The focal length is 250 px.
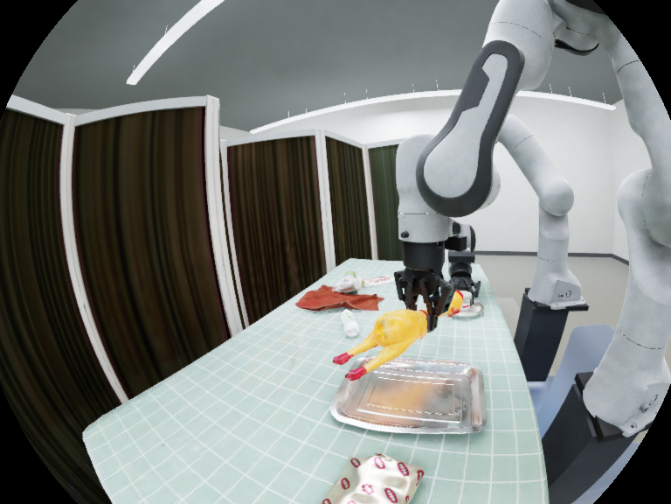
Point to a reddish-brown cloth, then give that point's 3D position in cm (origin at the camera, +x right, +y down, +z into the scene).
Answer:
[321, 299], at (-4.8, 16.0, 82.4)

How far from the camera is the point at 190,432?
28.4 cm

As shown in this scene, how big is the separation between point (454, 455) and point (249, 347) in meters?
0.50

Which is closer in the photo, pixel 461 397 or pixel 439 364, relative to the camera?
pixel 461 397

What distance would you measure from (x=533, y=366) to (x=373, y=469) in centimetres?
76.4

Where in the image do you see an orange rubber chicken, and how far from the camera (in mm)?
(412, 327), 381 mm

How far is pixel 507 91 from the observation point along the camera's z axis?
19.4cm

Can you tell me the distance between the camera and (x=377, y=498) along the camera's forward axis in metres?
0.17

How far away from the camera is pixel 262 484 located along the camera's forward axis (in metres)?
0.21

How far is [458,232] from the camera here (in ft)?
1.38

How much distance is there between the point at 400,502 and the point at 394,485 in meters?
0.03

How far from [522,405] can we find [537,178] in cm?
59.9

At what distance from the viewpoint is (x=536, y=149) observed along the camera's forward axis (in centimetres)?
52.0

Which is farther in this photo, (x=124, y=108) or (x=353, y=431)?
(x=124, y=108)

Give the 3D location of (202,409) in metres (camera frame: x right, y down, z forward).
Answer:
(-0.243, 0.287, 0.343)

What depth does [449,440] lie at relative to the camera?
0.26 m

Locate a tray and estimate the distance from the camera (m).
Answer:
(449, 389), 0.366 m

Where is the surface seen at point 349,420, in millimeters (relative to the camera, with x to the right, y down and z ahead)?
(22, 258, 320)

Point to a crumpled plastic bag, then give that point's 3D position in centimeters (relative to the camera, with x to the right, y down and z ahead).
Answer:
(350, 278), at (5.4, 9.5, 87.9)

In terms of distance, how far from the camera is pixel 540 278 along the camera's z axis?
23.28 inches

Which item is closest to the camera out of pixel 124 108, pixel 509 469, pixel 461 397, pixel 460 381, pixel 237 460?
pixel 509 469
